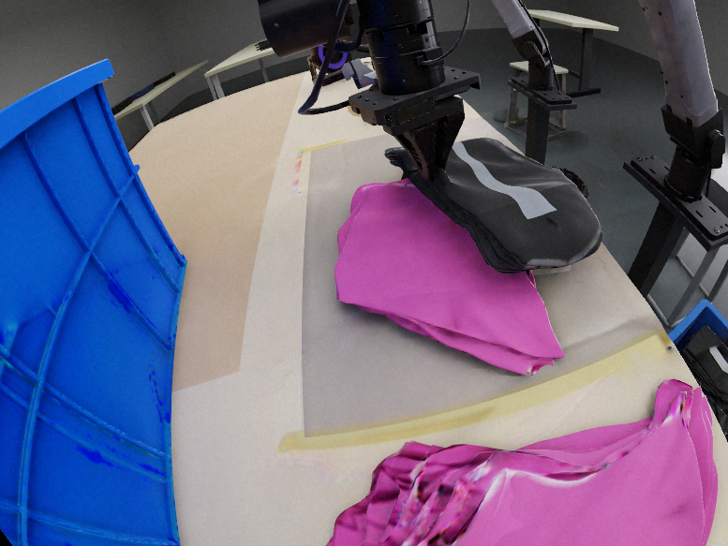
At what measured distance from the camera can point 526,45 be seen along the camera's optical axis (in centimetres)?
55.0

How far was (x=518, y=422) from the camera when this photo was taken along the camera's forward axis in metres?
0.230

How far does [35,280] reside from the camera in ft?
0.535

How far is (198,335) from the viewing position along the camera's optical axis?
362 mm

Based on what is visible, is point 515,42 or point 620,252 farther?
point 620,252

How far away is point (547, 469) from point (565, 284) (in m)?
0.194

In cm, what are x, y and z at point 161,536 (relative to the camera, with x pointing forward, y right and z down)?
(18.9, -17.8, 22.7)

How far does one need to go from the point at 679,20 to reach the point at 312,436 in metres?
0.522

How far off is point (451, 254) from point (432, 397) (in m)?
0.140

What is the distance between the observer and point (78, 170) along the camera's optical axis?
23.2 centimetres

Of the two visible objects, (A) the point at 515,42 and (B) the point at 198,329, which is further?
(A) the point at 515,42

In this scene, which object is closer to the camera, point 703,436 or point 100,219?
point 703,436

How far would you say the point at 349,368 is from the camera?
30.0cm

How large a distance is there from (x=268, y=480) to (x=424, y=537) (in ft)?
0.448

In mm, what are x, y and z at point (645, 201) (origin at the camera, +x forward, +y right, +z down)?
(1305, 1490, -356)

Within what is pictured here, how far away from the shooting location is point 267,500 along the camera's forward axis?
227 millimetres

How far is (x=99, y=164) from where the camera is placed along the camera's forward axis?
268 mm
